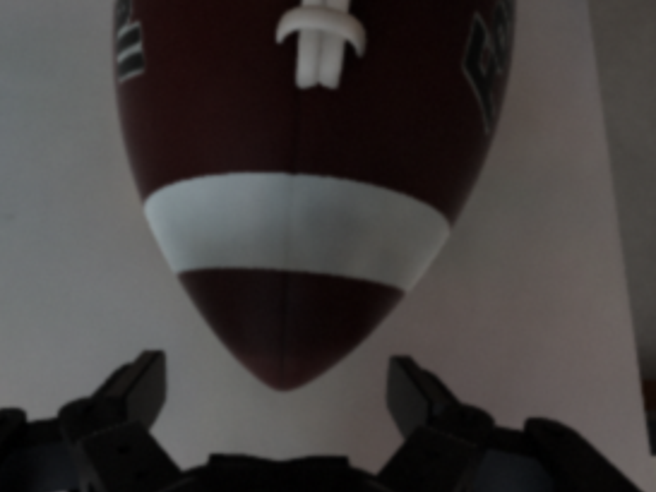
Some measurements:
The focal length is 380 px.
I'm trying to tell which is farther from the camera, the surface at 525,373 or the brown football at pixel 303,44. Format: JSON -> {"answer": "surface at 525,373"}
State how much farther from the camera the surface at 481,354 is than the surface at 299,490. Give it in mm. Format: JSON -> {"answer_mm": 158}
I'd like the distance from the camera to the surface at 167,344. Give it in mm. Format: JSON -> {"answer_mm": 198}
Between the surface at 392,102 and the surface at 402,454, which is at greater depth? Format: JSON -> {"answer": "surface at 392,102"}
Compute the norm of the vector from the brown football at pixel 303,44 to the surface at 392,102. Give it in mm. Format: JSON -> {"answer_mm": 25}
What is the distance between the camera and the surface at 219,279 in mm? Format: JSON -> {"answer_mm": 106}
